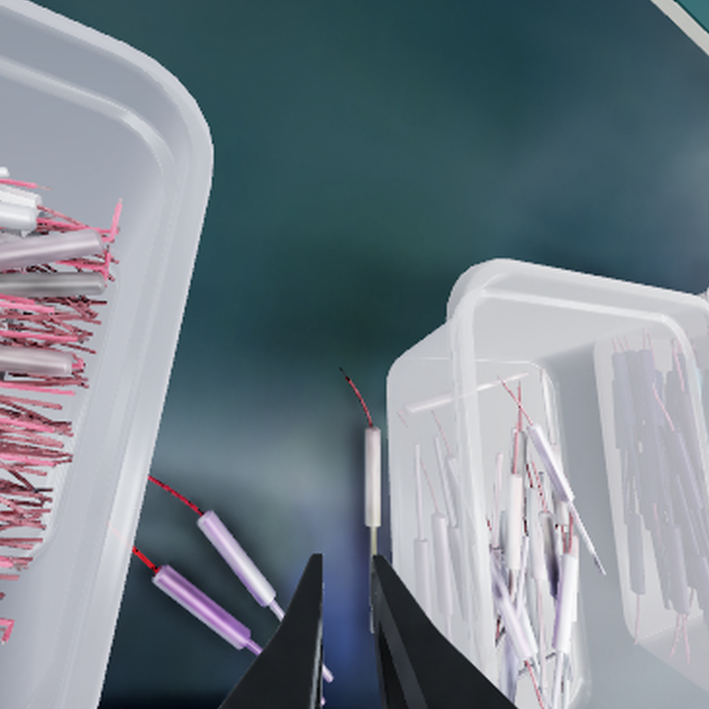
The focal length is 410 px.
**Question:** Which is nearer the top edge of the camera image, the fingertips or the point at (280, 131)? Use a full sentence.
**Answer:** The point at (280, 131) is closer to the top edge than the fingertips.

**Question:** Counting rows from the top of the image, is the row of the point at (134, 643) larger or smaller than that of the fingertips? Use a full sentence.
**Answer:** The row number is larger for the point at (134, 643).

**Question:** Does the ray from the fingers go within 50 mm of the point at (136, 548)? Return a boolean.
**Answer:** False

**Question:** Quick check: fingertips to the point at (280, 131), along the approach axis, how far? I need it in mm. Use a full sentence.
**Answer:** Moving straight along its axis, the tool tip reaches the level of the point at (280, 131) after 99 mm.

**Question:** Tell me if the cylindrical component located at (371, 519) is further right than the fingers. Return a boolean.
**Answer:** True

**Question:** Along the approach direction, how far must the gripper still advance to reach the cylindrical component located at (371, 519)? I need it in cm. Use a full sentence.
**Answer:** Projected onto the approach axis, the distance from the fingertips to the cylindrical component located at (371, 519) comes to 3.7 cm.

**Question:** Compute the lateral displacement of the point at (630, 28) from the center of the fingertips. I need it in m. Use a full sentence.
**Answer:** In the left-right direction, the point at (630, 28) is displaced from the claw by 0.222 m right.

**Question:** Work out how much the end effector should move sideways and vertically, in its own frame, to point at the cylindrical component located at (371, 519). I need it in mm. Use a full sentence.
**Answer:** To line the gripper up with the cylindrical component located at (371, 519) in its own frame, it should move 12 mm right and 14 mm down.

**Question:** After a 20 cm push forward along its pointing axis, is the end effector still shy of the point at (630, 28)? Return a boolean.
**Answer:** True

